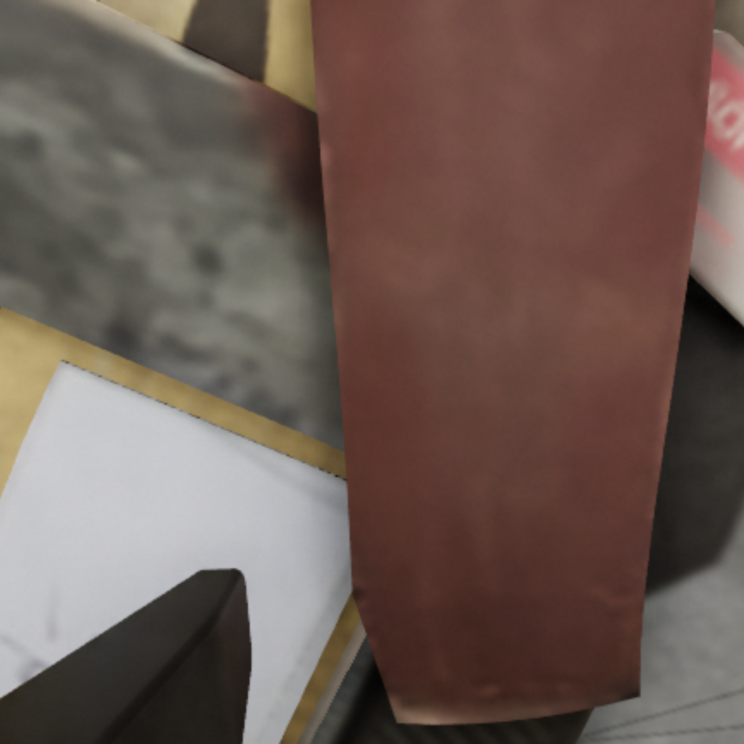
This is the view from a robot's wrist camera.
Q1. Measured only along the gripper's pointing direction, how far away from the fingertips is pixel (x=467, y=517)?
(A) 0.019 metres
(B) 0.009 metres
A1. (A) 0.019 metres

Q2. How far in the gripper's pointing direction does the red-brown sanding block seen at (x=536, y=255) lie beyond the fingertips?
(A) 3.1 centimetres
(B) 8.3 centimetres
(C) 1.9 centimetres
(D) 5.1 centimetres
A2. (C) 1.9 centimetres

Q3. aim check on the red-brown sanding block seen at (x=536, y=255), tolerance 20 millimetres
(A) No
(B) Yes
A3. (A) No

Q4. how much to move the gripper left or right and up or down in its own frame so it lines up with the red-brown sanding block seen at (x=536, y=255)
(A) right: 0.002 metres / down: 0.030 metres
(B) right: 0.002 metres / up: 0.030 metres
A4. (B) right: 0.002 metres / up: 0.030 metres

